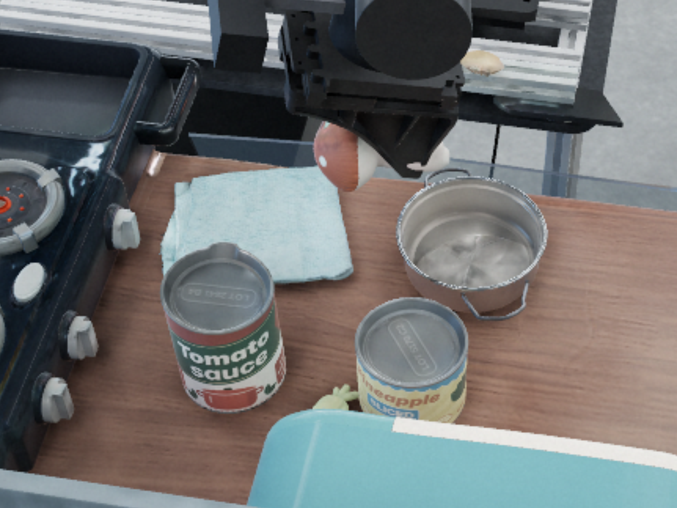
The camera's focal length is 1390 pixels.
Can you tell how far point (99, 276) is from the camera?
Maybe 0.918 m.
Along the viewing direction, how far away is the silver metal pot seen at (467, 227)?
The camera is 0.950 m from the silver metal pot seen at (467, 227).
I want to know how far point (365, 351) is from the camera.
It's roughly 0.825 m from the lens.
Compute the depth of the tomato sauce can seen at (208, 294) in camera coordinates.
Estimated at 0.825 m.
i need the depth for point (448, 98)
Depth: 0.788 m.
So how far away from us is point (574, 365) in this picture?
That's 0.871 m.
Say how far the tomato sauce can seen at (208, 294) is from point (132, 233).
~0.124 m
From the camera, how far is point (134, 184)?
Roughly 0.980 m.
